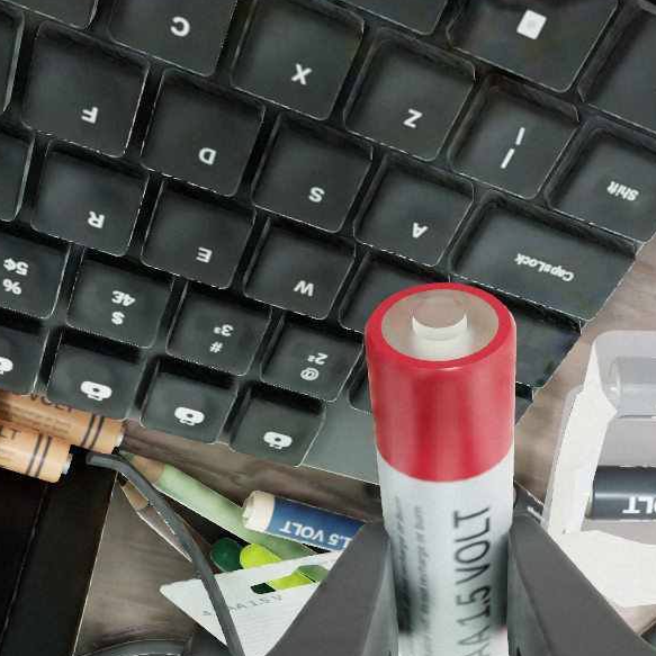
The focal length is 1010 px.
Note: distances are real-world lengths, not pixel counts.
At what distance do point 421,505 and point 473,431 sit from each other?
1.1cm

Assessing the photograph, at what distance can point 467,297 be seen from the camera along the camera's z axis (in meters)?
0.095

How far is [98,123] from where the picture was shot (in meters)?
0.166

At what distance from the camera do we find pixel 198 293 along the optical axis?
7.43 inches

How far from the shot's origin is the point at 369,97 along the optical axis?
0.162m

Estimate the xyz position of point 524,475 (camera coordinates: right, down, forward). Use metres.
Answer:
(0.051, 0.038, 0.257)

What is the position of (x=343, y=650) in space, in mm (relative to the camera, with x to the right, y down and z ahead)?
(1, 25, 78)

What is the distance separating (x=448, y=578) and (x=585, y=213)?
9.1 centimetres

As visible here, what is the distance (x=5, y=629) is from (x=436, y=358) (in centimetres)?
15.6

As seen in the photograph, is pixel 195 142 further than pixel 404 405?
Yes

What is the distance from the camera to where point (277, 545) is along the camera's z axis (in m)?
0.272

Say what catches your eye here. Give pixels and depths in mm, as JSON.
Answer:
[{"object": "copper battery", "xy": [54, 451], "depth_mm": 232}]

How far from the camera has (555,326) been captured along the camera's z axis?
19.2cm

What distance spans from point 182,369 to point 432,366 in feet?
0.400

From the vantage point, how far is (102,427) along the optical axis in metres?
0.238

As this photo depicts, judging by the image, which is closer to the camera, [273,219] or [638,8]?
[638,8]

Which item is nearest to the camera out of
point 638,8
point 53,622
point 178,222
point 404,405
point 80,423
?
point 404,405

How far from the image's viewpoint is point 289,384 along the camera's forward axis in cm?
20.2
